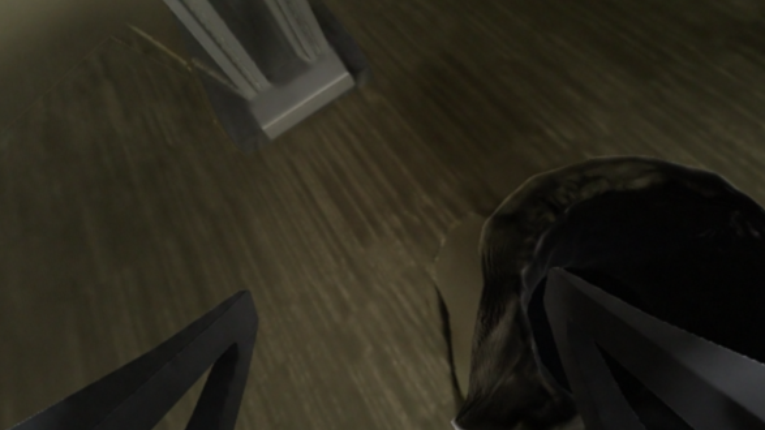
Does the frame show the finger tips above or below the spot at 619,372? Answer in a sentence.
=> The finger tips appear above the spot at 619,372 in the frame.
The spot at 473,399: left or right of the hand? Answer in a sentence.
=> The lateral correction needed for the spot at 473,399 is to the right.
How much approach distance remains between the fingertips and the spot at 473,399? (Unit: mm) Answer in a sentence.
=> For the fingertips to be even with the spot at 473,399, the arm must advance 89 millimeters.
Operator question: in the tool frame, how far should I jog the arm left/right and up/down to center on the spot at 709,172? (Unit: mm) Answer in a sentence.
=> The alignment correction needed for the spot at 709,172 in the end effector's frame is 266 millimeters right and 53 millimeters down.
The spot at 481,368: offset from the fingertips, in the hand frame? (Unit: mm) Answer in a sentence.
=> In gripper coordinates, the offset from the fingertips to the spot at 481,368 is 67 millimeters right, 174 millimeters down and 103 millimeters forward.
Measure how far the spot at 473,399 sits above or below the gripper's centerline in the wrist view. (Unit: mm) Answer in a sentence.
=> On the wrist cam picture, the spot at 473,399 is away from where the fingers aim, vertically, by 189 millimeters down.
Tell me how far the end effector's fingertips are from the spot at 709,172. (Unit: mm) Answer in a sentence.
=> Measured from the fingertips, the spot at 709,172 is 334 millimeters away.
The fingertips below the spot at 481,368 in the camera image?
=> No.
